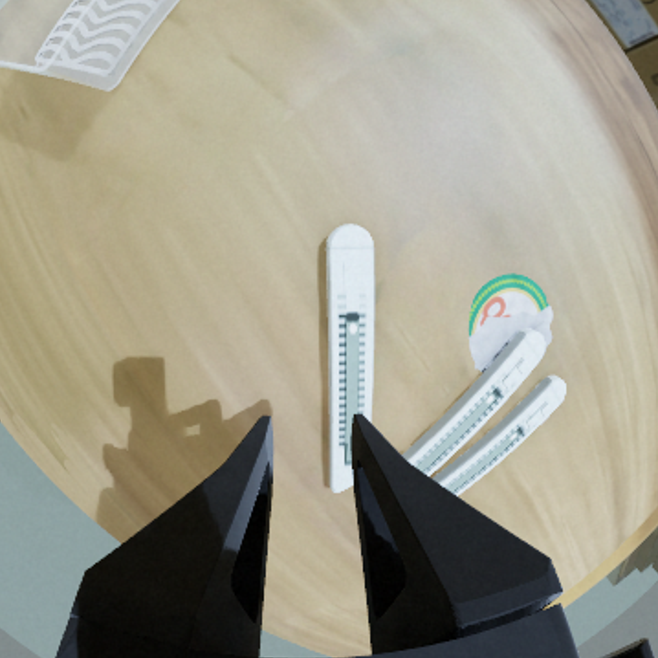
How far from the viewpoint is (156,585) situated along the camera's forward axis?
0.105ft

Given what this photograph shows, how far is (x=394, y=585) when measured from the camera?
0.237 feet

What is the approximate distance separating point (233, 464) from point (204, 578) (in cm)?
3.5

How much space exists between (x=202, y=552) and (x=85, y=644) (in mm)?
24

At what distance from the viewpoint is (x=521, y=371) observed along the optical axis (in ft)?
0.577

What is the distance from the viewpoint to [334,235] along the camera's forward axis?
15.5cm

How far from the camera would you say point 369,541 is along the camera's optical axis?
81 mm

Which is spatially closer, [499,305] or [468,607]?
[468,607]

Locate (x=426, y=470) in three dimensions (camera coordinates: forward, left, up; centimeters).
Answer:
(19.1, -6.1, -8.6)

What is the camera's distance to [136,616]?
0.026 meters

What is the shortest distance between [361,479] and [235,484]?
0.147 ft

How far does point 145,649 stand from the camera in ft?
0.075

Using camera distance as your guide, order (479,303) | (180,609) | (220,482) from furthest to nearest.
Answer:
(479,303) > (220,482) > (180,609)

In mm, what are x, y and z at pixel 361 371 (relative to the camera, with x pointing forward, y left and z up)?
(171, -17, -22)

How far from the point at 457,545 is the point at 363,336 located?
12.8cm

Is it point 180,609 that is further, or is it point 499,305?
point 499,305

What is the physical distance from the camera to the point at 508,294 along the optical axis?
7.08 inches

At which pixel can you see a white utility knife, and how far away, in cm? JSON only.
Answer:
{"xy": [345, 352], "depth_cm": 16.9}
